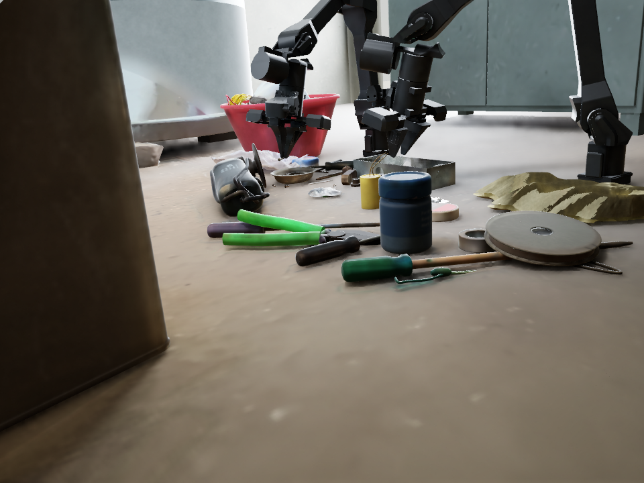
How much distance separates the camera from the black angle grinder at [239, 178]?
Answer: 933 mm
Depth reading at the pale yellow cloth at [549, 192]?
Answer: 801 mm
what depth is the surface at [349, 366] at
Answer: 439 mm
Taking depth into account, what's the distance between the surface at [353, 0] and the dark blue container at [395, 222]?
Answer: 796 mm
What's the distance from my viewpoint to the green handled pliers at [304, 231]?
Answer: 771 mm
i need the depth for the dark blue container at [395, 222]
Answer: 676 mm
The surface at [46, 204] or the surface at [600, 272], farther from camera?
Answer: the surface at [600, 272]
